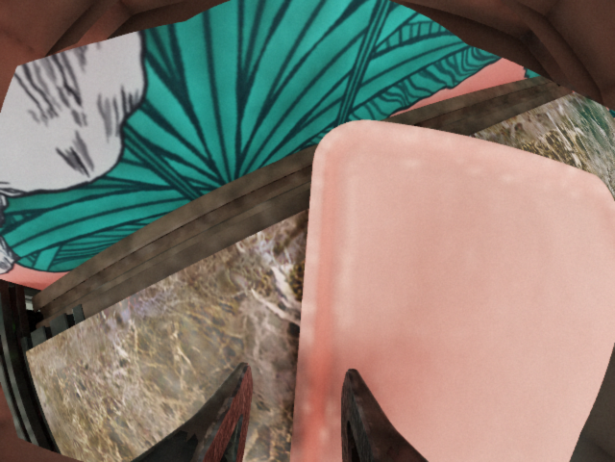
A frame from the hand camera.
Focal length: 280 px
- Which one is more distant from the lens: the spot at pixel (x=239, y=447) or the spot at pixel (x=208, y=340)? Return JSON.
- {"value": "spot at pixel (x=208, y=340)"}
- As seen in the photo, which lies farther from the camera: the spot at pixel (x=586, y=318) or the spot at pixel (x=550, y=111)? Return JSON.
- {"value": "spot at pixel (x=550, y=111)"}
- how far away is the spot at pixel (x=395, y=358) from the camera in this shot
In mm, please. Return JSON.
- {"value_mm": 113}
- How far back from the lens is the spot at pixel (x=151, y=357) in mm? Return JSON.
- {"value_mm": 114}
- Quick one: depth of the spot at pixel (x=274, y=447) in mm? Return JSON.
- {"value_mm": 101}
